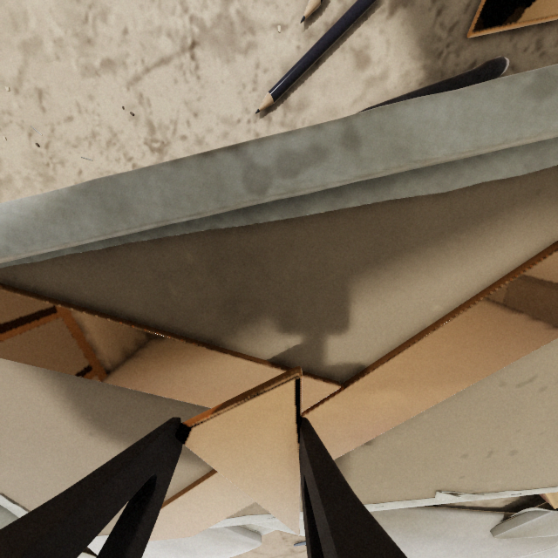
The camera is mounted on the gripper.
What's the depth to the small triangular panel at 252,418? [cm] Digits only.
6.2
Pick the nearer of the framed panel at 306,240 and the spot at pixel 389,411.
framed panel at 306,240
Estimate depth: the dark blue pencil at 333,33. [cm] Digits only.
11.8
Camera-to-spot at pixel 202,343 range? [cm] Digits only.
12.2
If I'm looking through this camera, how far away is the spot at pixel 125,274? [cm] Digits only.
10.7
